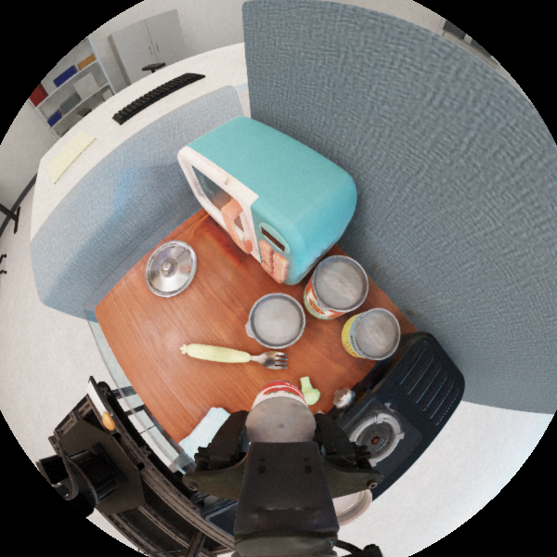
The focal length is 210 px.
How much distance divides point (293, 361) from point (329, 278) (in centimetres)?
12.9

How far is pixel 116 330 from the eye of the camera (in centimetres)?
28.5

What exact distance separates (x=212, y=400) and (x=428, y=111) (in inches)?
15.75

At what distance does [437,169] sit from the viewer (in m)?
0.124

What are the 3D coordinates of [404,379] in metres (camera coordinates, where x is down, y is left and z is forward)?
(0.137, -0.171, 0.231)

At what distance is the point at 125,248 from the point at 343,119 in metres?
0.436

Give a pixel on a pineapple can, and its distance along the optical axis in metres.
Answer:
[381, 335], 0.244 metres

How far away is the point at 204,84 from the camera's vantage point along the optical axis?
481mm

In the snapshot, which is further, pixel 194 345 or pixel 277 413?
pixel 194 345

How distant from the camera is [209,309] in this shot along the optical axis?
0.300 m

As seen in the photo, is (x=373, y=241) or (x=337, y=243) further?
(x=337, y=243)

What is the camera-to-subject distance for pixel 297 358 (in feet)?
0.925

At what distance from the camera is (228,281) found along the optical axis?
31.3cm

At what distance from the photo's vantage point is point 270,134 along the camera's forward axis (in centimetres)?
20.7

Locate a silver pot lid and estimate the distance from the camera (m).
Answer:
(165, 268), 0.305 m

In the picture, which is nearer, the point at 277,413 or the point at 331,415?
the point at 277,413

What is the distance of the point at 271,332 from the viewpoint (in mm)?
245

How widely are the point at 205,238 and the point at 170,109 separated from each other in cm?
49.0

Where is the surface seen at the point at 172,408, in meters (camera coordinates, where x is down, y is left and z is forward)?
(0.200, 0.163, 0.254)
